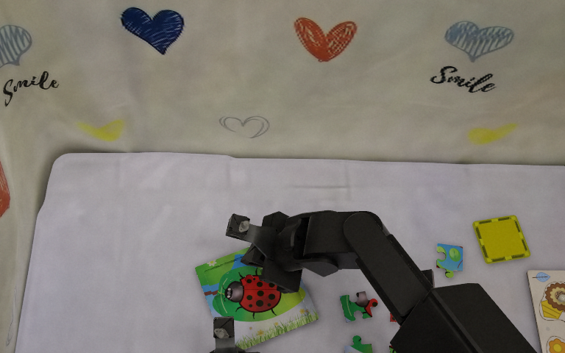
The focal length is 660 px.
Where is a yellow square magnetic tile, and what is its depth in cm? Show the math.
Pixel: (491, 234)
Endpoints: (478, 243), (523, 235)
Apparent size = √((523 - 478)² + (243 - 235)²) = 46 px
True size ≈ 7.7 cm
Depth = focal length × true size / apparent size = 660 × 7.7 / 46 = 110.5 cm
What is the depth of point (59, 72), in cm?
86.1
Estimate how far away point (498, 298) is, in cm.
101.6
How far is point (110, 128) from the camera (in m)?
1.02
